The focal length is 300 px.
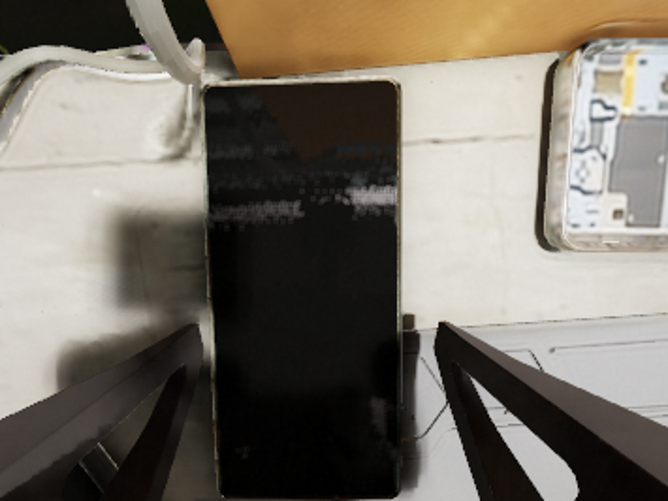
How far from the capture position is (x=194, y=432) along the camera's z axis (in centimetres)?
13.4

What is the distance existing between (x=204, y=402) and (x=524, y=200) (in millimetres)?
165

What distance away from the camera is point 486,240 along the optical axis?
5.27 inches

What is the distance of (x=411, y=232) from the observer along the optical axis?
0.432 feet

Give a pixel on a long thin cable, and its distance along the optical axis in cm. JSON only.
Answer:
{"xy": [142, 8], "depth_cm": 4.4}

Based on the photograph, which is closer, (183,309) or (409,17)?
(409,17)

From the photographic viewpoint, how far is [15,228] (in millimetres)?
123

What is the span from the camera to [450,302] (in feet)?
0.44

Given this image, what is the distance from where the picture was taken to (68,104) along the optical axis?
0.12 m

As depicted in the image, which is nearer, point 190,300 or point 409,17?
point 409,17

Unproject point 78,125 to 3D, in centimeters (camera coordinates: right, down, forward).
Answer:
(-10.7, -5.2, 12.1)

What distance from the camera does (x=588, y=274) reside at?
137 millimetres

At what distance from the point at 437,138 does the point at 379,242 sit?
51 mm

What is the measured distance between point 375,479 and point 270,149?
0.14m

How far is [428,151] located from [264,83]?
0.07 m

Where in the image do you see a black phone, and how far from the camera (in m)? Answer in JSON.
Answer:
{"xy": [335, 153], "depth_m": 0.115}

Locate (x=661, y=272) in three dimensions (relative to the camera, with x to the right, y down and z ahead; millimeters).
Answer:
(139, 9, 139)

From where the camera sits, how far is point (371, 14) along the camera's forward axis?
0.10 meters
